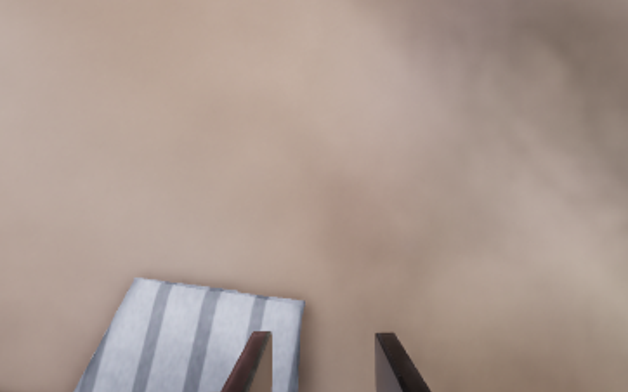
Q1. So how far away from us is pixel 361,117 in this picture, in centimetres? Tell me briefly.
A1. 16.7 centimeters, roughly.

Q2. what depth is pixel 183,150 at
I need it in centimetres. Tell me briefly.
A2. Approximately 16.6 centimeters.

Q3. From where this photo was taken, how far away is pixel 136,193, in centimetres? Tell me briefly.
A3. Depth: 16.4 centimeters.

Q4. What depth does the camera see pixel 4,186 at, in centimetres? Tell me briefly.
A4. 16.5 centimeters from the camera.

